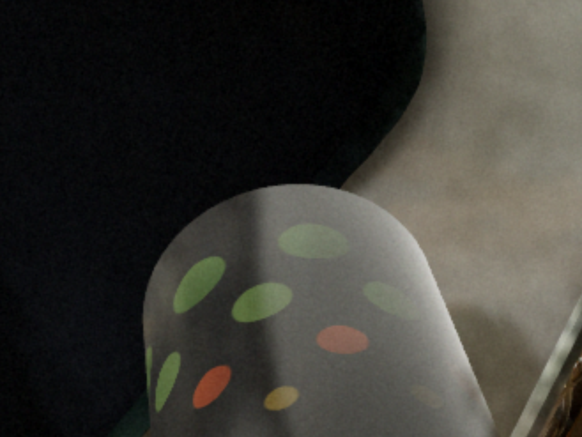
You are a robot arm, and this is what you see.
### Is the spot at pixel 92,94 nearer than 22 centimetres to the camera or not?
No.

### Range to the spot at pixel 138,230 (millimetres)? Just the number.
317

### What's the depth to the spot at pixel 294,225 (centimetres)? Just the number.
20.5

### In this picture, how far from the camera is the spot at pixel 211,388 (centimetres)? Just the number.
18.0

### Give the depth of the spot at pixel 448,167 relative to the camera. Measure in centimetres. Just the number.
33.9

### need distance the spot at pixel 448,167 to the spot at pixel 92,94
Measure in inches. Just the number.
3.1

